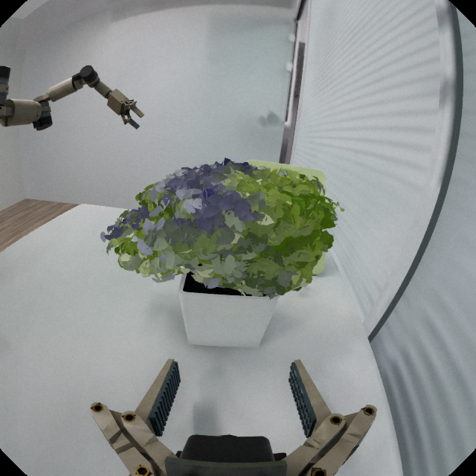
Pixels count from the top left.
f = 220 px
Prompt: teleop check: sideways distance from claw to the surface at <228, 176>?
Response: 4 mm to the left.

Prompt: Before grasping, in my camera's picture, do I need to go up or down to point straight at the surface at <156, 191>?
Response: Up.

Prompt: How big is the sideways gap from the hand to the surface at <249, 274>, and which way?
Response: 11 mm to the right.

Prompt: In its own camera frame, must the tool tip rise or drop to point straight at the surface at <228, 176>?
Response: Up.

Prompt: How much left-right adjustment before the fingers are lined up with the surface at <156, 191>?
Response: 58 mm to the left.

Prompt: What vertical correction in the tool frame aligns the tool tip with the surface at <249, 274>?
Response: 66 mm up.

